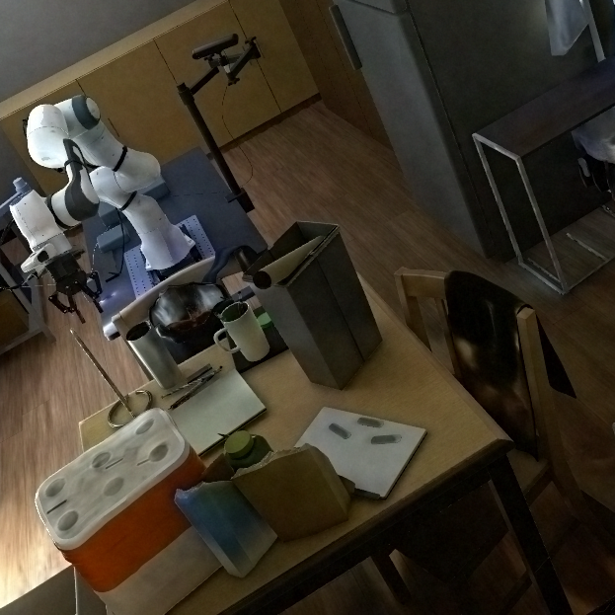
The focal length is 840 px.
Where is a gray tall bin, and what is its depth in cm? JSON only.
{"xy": [301, 310], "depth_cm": 192.8}
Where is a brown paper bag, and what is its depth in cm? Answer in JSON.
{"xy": [300, 505], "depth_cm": 168.8}
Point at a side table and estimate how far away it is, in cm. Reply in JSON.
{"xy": [516, 127], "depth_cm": 312.0}
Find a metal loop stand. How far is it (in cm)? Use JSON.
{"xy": [125, 403], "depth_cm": 231.6}
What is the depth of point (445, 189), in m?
3.516
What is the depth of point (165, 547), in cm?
166.6
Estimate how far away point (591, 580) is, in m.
2.251
